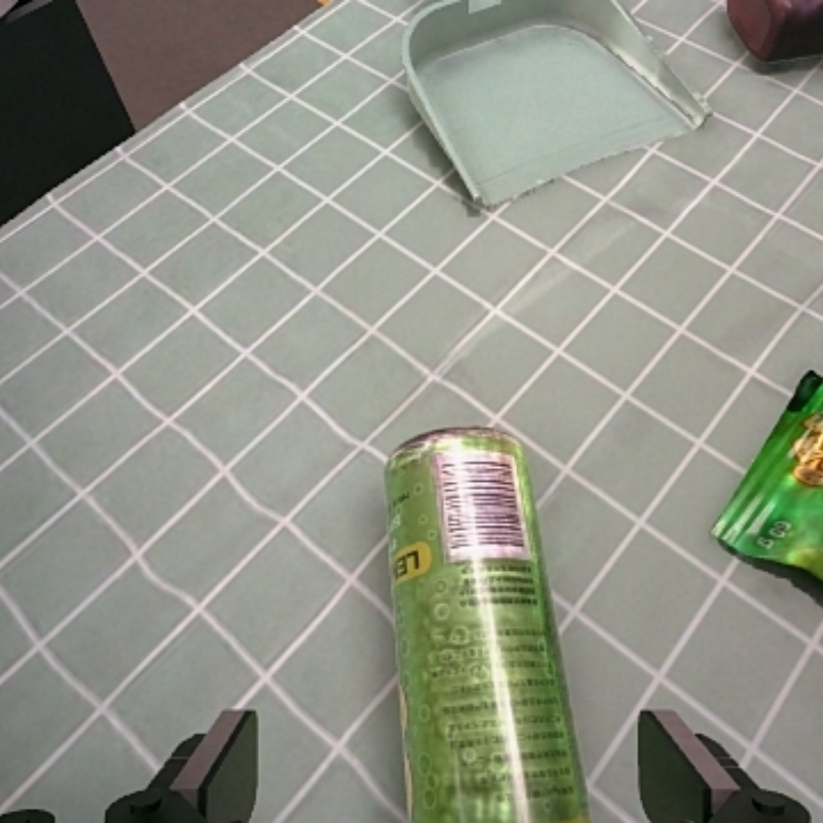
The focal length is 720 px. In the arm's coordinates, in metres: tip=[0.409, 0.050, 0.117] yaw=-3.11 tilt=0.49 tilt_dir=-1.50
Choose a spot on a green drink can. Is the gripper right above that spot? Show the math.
Green drink can: at (458, 558)
Spot straight below the gripper: (446, 753)
Offset right in the picture ≈ 0.004 m
Offset up in the picture ≈ 0.058 m
Picture right, in the arm's axes = (cos(yaw), sin(yaw)) = (cos(-3.11), sin(-3.11)) = (-1.000, -0.032)
Picture up, in the arm's axes = (-sin(yaw), cos(yaw)) = (0.032, -1.000)
Move = offset right × picture right + offset up × picture up = 0.004 × (-1.000, -0.032) + 0.058 × (0.032, -1.000) = (-0.002, -0.058) m
Target = tip + move = (0.409, 0.050) + (-0.002, -0.058) = (0.407, -0.008) m
Length of the move = √((-0.002)² + (-0.058)²) = 0.058 m
Lined up (within 0.02 m)? 0.058 ≥ 0.02, so no
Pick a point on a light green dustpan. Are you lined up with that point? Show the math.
Light green dustpan: at (515, 120)
Spot straight below the gripper: (446, 753)
Offset right in the picture ≈ 0.045 m
Offset up in the picture ≈ 0.332 m
Picture right, in the arm's axes = (cos(yaw), sin(yaw)) = (cos(-3.11), sin(-3.11)) = (-1.000, -0.032)
Picture up, in the arm's axes = (-sin(yaw), cos(yaw)) = (0.032, -1.000)
Move = offset right × picture right + offset up × picture up = 0.045 × (-1.000, -0.032) + 0.332 × (0.032, -1.000) = (-0.034, -0.333) m
Target = tip + move = (0.409, 0.050) + (-0.034, -0.333) = (0.375, -0.283) m
Length of the move = √((-0.034)² + (-0.333)²) = 0.335 m
Lined up (within 0.02 m)? 0.335 ≥ 0.02, so no
